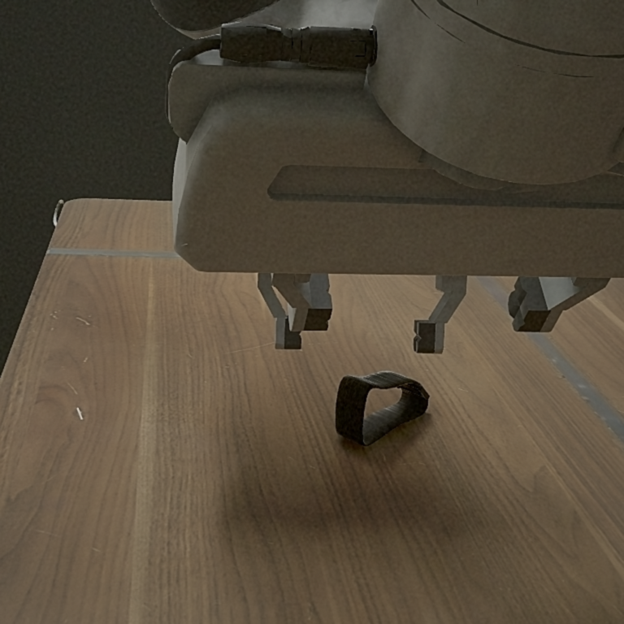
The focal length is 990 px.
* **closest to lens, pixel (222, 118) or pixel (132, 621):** pixel (222, 118)
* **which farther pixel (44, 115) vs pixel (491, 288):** pixel (44, 115)
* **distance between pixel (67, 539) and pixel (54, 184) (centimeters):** 191
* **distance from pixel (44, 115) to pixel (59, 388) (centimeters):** 169
